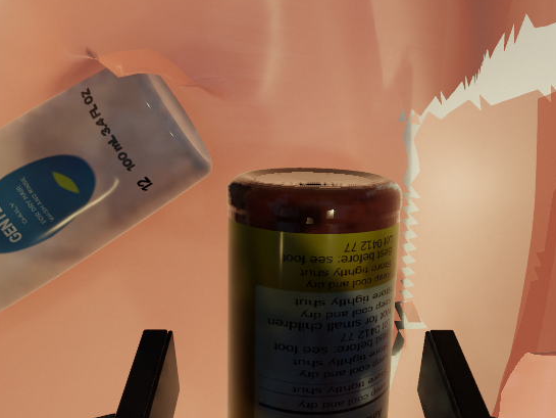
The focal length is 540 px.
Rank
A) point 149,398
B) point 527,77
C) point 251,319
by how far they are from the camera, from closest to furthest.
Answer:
point 149,398 < point 251,319 < point 527,77

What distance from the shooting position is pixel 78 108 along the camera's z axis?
15.2 centimetres

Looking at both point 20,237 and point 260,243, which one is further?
point 20,237

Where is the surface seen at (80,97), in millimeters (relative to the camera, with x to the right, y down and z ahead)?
(-55, -31, 153)

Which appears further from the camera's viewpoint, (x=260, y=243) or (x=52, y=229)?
(x=52, y=229)

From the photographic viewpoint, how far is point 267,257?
5.34 inches

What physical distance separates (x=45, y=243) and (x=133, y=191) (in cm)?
3.0

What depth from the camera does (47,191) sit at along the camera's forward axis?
153 mm

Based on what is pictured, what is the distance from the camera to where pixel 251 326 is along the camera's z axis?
0.142m

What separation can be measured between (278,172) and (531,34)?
0.091m

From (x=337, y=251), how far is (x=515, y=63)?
92 millimetres

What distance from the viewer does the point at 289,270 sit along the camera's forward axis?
0.134 metres

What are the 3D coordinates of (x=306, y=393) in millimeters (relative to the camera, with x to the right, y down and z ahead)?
(7, 47, 139)

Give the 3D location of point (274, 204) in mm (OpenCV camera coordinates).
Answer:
(-1, -1, 132)

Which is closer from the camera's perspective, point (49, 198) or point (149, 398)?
point (149, 398)

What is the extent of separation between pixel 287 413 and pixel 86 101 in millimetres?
100

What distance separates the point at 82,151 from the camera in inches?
5.95

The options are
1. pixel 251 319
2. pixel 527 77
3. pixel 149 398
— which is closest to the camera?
pixel 149 398

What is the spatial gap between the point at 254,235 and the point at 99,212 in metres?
0.050

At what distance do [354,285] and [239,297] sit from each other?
31mm

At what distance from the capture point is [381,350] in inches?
5.73

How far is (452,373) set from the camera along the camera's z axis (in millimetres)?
124

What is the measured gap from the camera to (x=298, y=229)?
131mm
